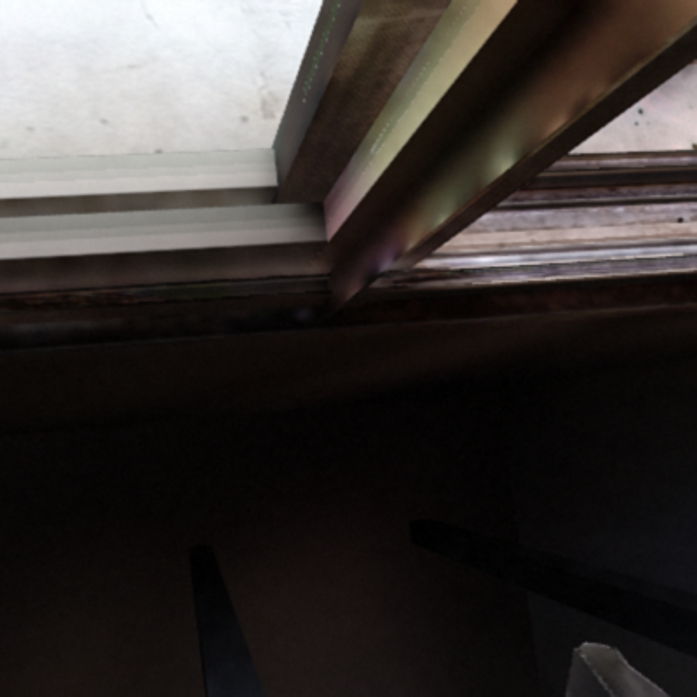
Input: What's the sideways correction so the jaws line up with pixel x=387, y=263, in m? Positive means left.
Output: -0.052
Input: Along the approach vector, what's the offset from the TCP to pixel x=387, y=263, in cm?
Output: 17.6
